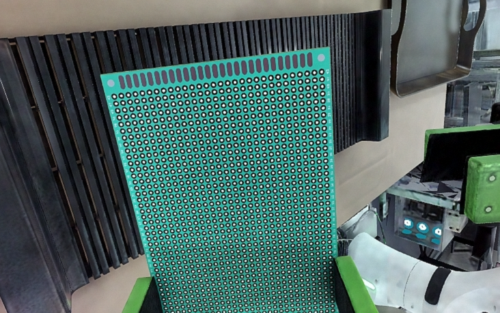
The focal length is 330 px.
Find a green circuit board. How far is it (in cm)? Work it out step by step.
Pixel: (249, 238)
Opposite edges: (128, 187), (334, 179)
Apparent size = sqrt((334 - 128)^2 + (187 - 179)^2) = 206 px
Physical size ≈ 8.0 cm
Depth = focal length * physical size / apparent size = 330 * 8.0 / 206 = 12.8 cm
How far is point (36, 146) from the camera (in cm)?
21.3
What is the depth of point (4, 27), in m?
0.213
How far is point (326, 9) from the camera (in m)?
0.429
